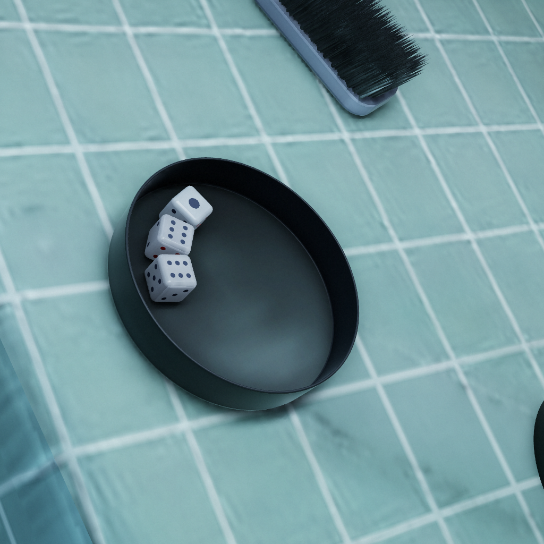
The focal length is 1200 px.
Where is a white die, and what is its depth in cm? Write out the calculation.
Pixel: (174, 277)
Edge pixels: (145, 278), (195, 278)
Span in the image = 195 − 145 = 50 px
Real span ≈ 1.5 cm
Depth = focal length × real span ÷ span in the image = 1200 × 1.5 ÷ 50 = 36.0 cm
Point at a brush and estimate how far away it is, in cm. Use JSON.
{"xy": [323, 33], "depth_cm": 44.9}
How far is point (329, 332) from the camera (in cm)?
39.3
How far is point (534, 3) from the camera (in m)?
0.575
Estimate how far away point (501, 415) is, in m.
0.421
